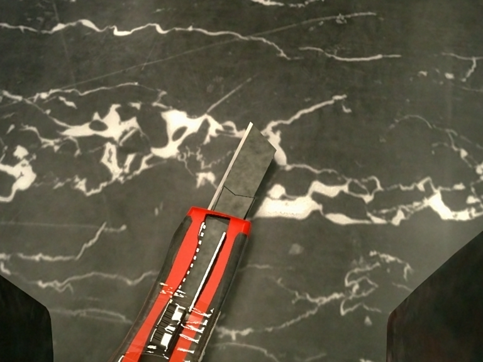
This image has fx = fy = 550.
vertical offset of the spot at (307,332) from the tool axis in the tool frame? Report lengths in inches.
down: 3.6
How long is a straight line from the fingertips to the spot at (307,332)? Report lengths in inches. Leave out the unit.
6.8
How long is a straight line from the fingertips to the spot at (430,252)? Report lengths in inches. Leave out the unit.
7.7
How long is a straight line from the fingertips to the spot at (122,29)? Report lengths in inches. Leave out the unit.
10.1
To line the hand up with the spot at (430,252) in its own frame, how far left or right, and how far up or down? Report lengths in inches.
right: 3.6 and down: 2.4
